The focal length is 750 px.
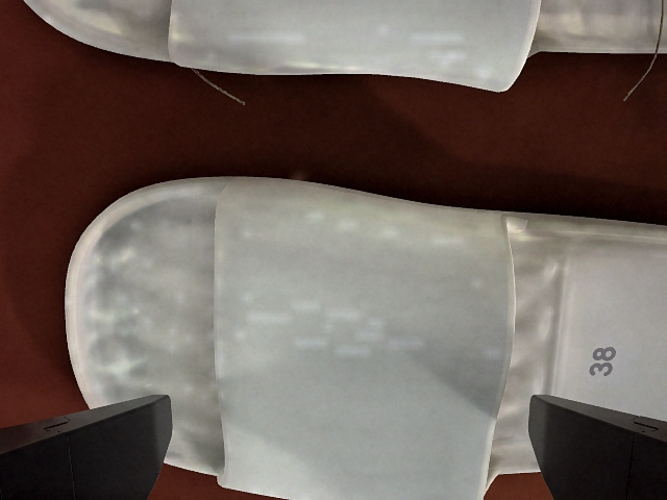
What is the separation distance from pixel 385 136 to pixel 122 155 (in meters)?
0.075

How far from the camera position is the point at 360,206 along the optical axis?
189mm

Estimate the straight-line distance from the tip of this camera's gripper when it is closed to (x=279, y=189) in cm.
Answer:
6.0

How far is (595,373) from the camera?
240mm

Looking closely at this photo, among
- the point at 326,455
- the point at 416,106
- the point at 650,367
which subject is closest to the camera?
the point at 326,455

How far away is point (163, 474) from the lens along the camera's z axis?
0.248 m

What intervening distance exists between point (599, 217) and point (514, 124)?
42 millimetres

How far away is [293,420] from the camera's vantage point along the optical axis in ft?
0.631

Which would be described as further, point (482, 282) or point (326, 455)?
point (326, 455)

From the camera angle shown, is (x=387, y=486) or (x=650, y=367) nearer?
(x=387, y=486)

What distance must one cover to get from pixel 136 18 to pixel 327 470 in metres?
0.127

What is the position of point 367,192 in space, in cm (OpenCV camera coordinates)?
(1.0, -1.7, 22.3)

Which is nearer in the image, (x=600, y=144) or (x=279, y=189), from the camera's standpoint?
(x=279, y=189)

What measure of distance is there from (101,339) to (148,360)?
15mm

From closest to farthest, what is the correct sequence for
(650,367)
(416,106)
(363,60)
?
1. (363,60)
2. (416,106)
3. (650,367)

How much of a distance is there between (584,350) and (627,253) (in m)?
0.034

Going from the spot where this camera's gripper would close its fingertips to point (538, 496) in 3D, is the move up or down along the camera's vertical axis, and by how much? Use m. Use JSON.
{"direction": "down", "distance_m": 0.050}

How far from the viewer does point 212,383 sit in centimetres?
22.8

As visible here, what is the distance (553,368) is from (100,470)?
147mm

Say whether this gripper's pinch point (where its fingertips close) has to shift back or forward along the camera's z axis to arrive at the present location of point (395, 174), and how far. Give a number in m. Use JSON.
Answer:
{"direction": "forward", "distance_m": 0.040}

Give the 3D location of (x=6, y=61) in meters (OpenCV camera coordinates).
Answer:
(-0.087, -0.050, 0.201)

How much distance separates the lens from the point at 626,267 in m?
0.228

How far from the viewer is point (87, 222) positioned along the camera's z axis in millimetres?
218

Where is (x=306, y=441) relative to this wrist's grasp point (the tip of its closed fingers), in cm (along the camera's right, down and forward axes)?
(-1.1, 1.1, 1.3)

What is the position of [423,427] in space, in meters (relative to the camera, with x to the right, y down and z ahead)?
(0.022, 0.043, 0.182)

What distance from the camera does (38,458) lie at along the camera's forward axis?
0.119 meters

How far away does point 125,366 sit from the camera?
221mm
